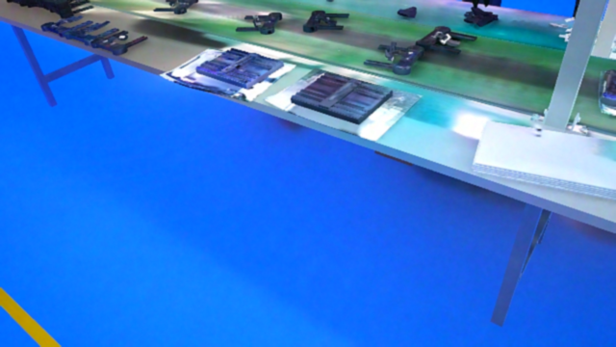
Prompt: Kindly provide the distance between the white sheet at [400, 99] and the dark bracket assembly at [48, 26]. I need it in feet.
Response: 4.9 ft

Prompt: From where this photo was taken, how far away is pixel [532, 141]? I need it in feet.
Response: 3.3 ft

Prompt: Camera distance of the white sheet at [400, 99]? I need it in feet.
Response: 4.1 ft

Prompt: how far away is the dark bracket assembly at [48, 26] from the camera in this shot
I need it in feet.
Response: 6.1 ft

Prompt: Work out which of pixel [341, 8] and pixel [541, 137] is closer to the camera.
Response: pixel [541, 137]

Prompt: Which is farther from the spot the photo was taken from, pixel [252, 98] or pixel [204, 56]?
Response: pixel [204, 56]

